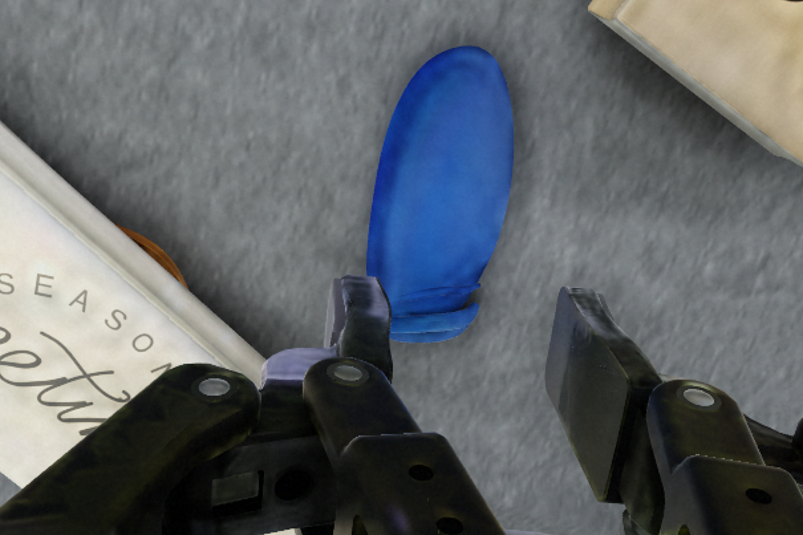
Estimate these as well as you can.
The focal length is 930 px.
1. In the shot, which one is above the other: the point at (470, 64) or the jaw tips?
the point at (470, 64)
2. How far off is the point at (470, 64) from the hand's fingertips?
roughly 5.4 cm
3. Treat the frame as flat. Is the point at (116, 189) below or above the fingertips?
above
